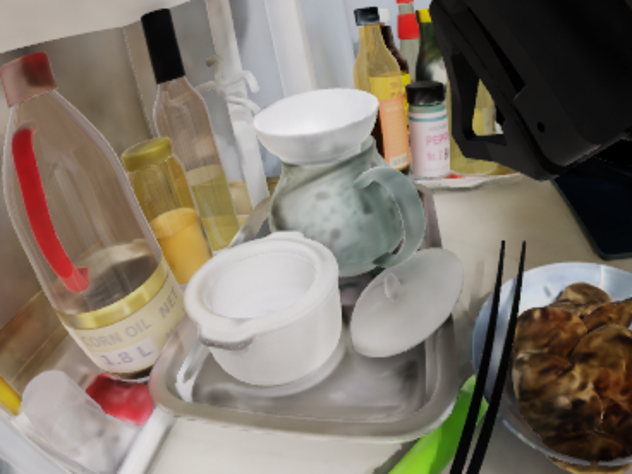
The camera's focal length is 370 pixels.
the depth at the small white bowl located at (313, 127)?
36.3 centimetres
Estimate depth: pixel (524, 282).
26.5 centimetres
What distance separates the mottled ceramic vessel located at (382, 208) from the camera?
30.6 centimetres
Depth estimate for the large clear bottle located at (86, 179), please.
21.1 centimetres
